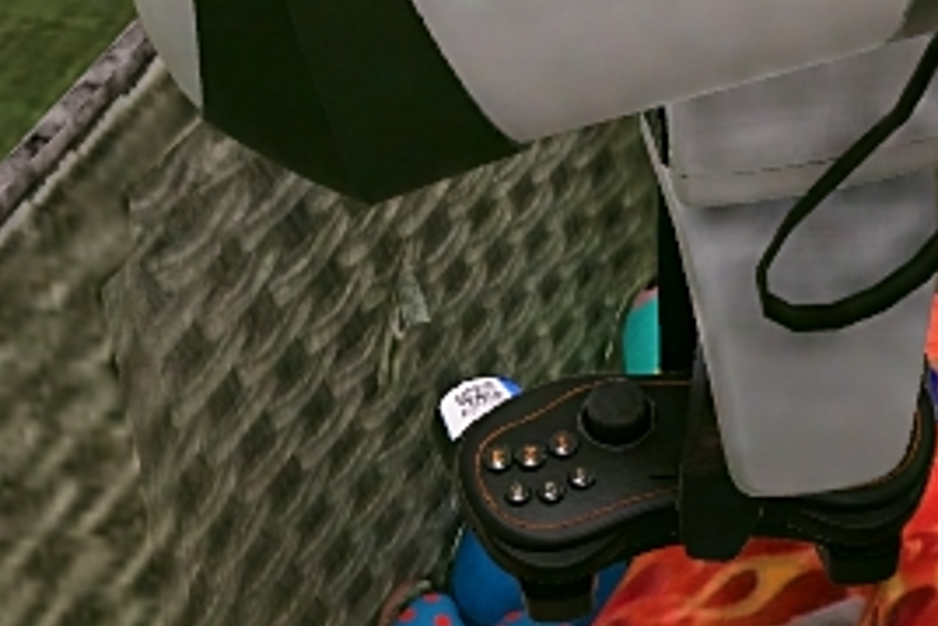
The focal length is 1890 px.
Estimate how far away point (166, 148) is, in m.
0.579
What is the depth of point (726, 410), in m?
0.400
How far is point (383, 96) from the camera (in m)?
0.273
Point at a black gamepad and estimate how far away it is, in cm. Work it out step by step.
Location: (579, 459)
Endpoints: (561, 377), (565, 621)
Size in the image = √((565 - 561)² + (621 - 377)²) = 244 px
Actual size ≈ 7.3 cm
Depth = focal length × actual size / size in the image = 1890 × 7.3 / 244 = 56.5 cm
